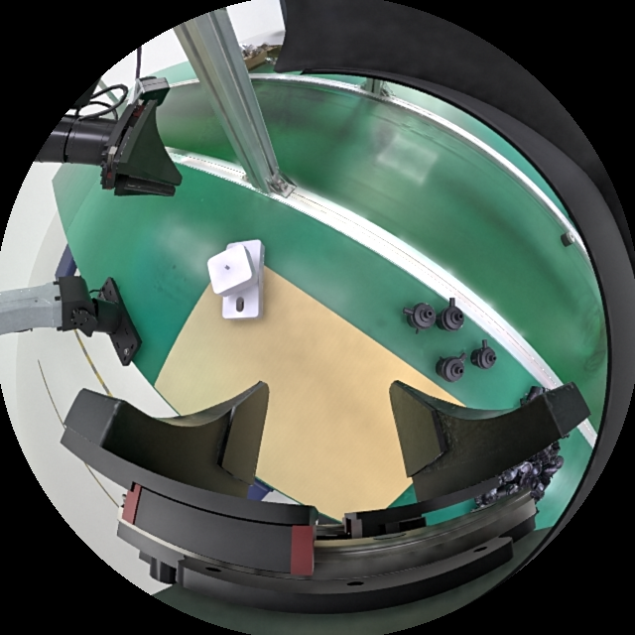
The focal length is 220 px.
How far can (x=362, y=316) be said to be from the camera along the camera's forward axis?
0.992ft

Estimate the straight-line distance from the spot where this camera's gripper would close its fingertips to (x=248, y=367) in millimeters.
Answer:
198

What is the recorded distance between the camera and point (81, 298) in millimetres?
205

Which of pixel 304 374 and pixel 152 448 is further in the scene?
pixel 304 374

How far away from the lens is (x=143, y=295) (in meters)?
0.335

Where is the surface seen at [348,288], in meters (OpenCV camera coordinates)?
(0.044, -0.041, 0.308)

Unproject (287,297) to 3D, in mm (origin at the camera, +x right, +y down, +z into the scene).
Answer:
(-42, -28, 310)

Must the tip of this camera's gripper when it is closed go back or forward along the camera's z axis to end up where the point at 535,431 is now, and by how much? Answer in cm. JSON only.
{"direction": "back", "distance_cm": 10.8}

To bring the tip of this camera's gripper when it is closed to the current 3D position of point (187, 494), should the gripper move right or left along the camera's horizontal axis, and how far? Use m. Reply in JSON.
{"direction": "left", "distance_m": 0.026}

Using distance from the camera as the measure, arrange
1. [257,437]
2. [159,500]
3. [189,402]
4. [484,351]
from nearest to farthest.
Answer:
[159,500], [257,437], [484,351], [189,402]

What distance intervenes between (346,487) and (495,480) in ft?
0.962

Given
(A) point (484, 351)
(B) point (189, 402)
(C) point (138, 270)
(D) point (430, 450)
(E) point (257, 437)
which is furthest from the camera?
(C) point (138, 270)

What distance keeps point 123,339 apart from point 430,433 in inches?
18.68

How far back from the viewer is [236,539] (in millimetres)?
18

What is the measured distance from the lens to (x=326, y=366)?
0.966ft

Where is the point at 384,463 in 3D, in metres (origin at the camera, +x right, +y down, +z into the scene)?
(0.099, 0.216, 0.270)

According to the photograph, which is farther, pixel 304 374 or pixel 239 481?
pixel 304 374

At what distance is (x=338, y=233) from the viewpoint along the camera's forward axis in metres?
0.320

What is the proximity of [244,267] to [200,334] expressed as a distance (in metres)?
0.140

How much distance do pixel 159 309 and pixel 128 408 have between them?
383 millimetres

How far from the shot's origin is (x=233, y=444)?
8.0cm

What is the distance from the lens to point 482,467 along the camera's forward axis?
0.146 feet

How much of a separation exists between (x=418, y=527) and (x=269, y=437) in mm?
289

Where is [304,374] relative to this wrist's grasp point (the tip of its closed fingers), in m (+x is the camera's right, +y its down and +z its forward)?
(-0.025, 0.037, 0.158)

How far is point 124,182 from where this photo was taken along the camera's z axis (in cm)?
15.3

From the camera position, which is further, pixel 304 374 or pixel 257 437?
pixel 304 374

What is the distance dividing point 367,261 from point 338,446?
0.885 feet
